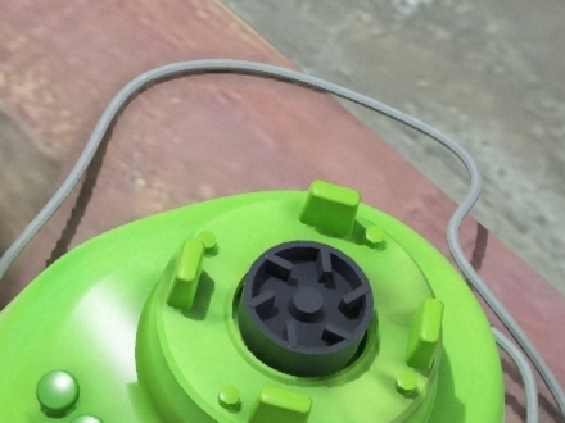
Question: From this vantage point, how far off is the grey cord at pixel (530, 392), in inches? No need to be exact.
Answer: Looks like 33 inches.

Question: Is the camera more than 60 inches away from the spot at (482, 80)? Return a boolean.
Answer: true

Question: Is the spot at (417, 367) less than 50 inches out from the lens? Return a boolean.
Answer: true

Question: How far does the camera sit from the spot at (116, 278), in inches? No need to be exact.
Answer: 30 inches.

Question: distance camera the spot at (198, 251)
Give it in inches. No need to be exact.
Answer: It's roughly 28 inches from the lens.

